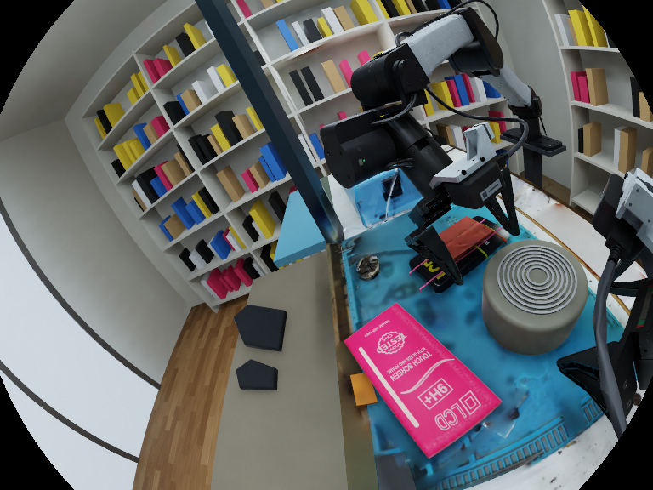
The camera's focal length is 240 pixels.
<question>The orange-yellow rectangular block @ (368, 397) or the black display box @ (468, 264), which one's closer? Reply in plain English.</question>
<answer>The orange-yellow rectangular block, it seems.</answer>
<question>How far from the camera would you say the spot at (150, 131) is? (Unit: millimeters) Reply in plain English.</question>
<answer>Around 1164 millimeters.</answer>
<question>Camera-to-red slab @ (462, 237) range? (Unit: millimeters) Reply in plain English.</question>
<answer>The camera is 319 millimeters from the red slab @ (462, 237).</answer>
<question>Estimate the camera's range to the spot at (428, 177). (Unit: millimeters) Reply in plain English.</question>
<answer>It's 239 millimeters away.</answer>
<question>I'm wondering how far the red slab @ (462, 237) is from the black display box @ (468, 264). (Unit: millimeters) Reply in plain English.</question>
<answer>That's roughly 51 millimeters.</answer>
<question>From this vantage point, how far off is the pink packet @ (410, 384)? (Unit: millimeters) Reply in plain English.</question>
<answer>Depth: 198 millimeters.</answer>
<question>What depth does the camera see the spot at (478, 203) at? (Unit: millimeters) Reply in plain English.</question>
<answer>163 millimeters, roughly.</answer>
